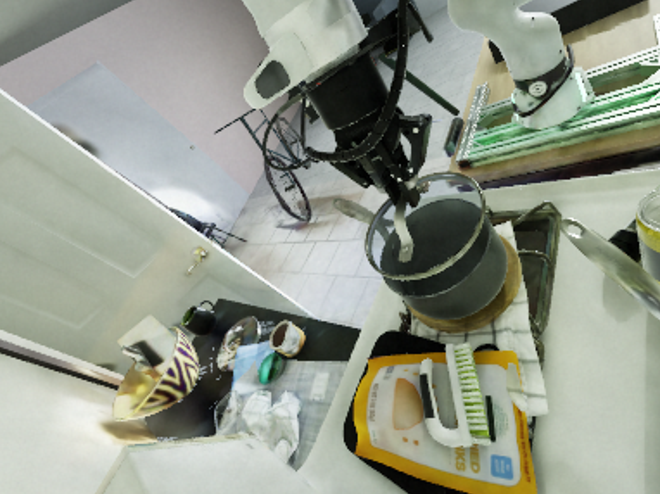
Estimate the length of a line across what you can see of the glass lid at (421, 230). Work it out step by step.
Actual span ≈ 16.0 cm
Edge pixels: (371, 264), (481, 190)
Span in the image = √((481 - 371)² + (264 - 190)²) = 133 px
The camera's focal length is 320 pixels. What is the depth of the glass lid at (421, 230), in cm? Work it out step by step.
Depth = focal length × actual span / span in the image = 320 × 16.0 / 133 = 38.5 cm
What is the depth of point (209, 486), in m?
0.292
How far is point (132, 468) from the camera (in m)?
0.298
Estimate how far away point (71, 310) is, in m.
1.314
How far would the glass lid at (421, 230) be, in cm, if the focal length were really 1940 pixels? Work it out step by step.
Depth = focal length × actual span / span in the image = 1940 × 16.0 / 133 = 233.4 cm
